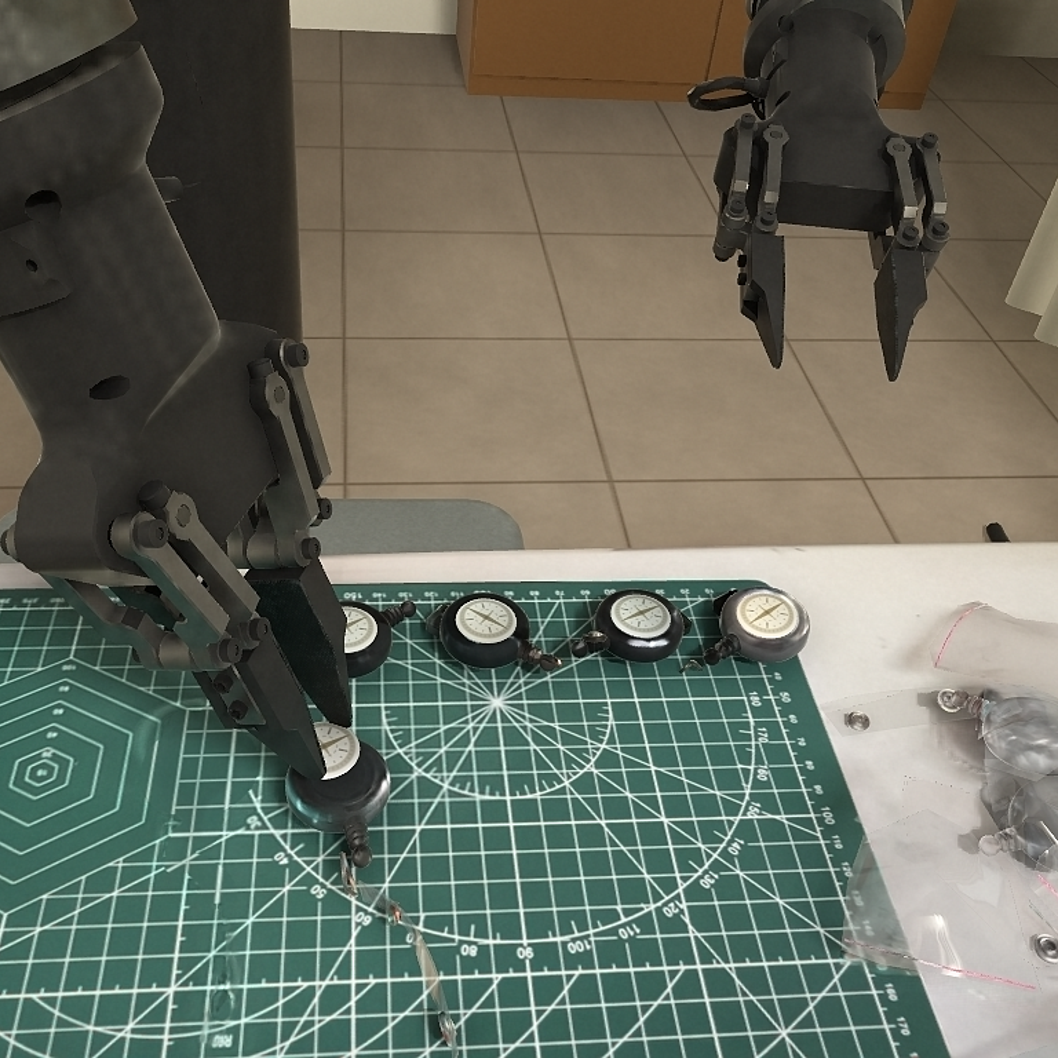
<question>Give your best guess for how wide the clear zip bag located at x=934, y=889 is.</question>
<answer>5.1 centimeters.</answer>
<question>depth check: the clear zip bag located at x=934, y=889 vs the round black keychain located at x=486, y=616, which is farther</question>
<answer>The round black keychain.</answer>
